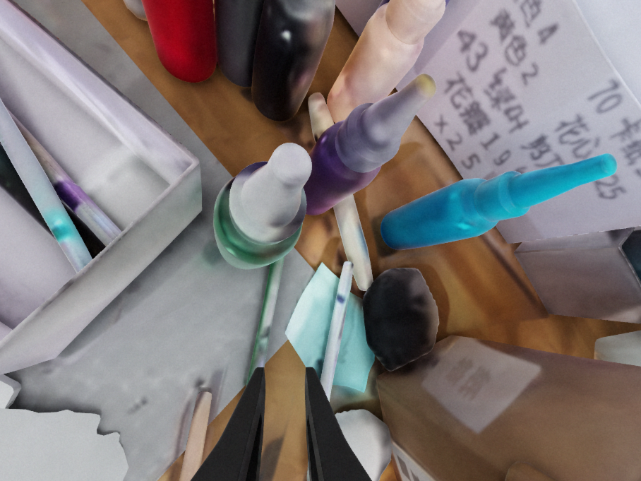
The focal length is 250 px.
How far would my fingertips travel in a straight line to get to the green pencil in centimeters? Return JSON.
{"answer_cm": 4.8}
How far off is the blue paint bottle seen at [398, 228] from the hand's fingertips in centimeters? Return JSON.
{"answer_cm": 11.8}
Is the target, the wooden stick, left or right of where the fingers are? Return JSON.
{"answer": "left"}
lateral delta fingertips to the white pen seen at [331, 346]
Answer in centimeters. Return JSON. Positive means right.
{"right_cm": 2.9}
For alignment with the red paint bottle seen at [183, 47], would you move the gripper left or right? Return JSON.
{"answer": "left"}
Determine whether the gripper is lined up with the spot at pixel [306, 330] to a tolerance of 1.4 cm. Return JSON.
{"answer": false}
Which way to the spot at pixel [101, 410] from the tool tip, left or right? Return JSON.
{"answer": "left"}
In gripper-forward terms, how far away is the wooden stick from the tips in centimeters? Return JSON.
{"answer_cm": 1.3}
